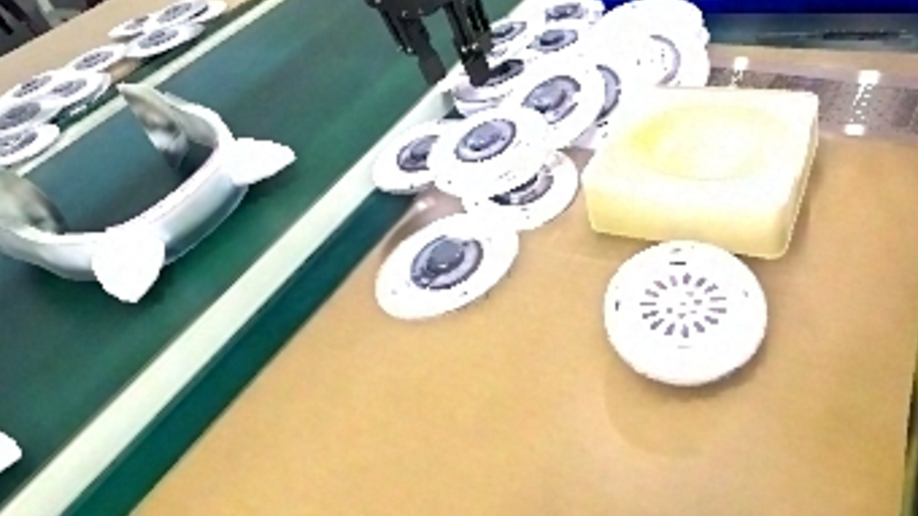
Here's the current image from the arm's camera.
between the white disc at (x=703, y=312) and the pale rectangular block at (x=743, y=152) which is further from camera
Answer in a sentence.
The pale rectangular block is farther.
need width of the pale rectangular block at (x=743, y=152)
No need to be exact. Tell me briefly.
5 in
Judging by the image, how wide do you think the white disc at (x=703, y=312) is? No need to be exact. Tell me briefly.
About 3 in.
